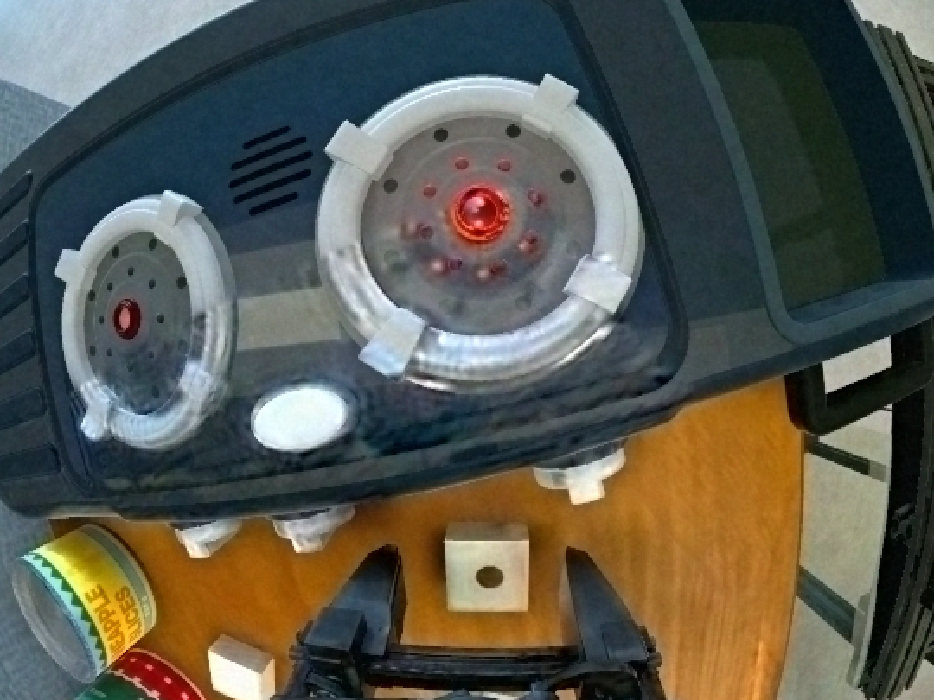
**Report the horizontal and vertical correction that brings the gripper in line with pixel (746, 572). Answer in inches. Tell me briefly.**
Move the gripper 4.5 in to the right and 0.9 in down.

**Alignment to pixel (485, 491), two components please: lateral and vertical. Answer in inches. Tell me briefly.**
That's 0.0 in to the right and 0.9 in up.

**Are my finger tips less than 2 in off from pixel (680, 581)? Yes or no?**
no

**Compute the distance along the gripper's forward axis from the finger tips to pixel (485, 491). Answer in inches. Tell me briefly.**
About 0.8 in, forward only.

**I need the approach-axis distance from the fingertips to pixel (746, 572). Answer in inches. Tell me briefly.**
About 0.6 in along the axis.

